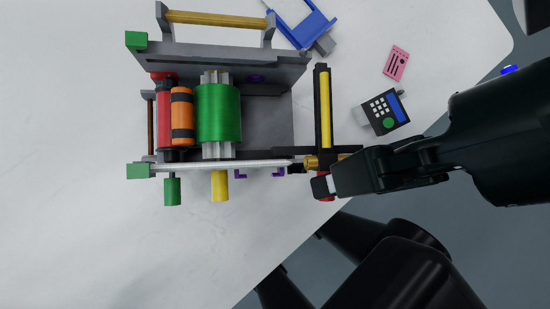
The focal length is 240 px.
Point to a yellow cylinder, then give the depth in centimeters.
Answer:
(223, 194), 24.3 centimeters

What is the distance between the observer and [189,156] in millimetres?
293

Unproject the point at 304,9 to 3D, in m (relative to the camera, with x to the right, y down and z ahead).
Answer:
(0.047, -0.227, 0.376)

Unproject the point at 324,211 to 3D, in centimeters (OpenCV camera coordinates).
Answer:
(7.5, 8.8, 36.9)

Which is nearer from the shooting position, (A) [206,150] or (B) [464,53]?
(A) [206,150]

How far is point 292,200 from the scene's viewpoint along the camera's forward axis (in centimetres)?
35.9

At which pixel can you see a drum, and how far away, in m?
(217, 123), 0.230 m

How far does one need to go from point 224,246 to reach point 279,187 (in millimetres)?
112

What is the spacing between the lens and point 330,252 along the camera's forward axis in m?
1.156

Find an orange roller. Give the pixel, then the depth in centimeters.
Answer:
[183,116], 23.0 centimeters

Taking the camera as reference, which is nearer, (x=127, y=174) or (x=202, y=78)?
(x=127, y=174)

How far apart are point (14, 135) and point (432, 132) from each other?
1573 mm

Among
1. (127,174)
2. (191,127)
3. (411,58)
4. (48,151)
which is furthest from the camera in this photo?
(411,58)

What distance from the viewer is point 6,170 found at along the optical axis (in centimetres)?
28.6

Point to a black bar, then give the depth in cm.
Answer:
(323, 158), 23.1 cm

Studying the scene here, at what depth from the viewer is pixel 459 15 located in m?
0.450

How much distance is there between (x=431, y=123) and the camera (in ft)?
1.383

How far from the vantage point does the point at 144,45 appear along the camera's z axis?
0.623 feet

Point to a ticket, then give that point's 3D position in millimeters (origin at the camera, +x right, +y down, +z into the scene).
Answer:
(396, 61), at (206, -158, 410)

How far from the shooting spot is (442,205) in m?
1.311

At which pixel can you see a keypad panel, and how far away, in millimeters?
(384, 105), 331 millimeters

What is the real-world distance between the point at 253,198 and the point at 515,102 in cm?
28.7

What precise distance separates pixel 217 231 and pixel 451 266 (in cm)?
32.6
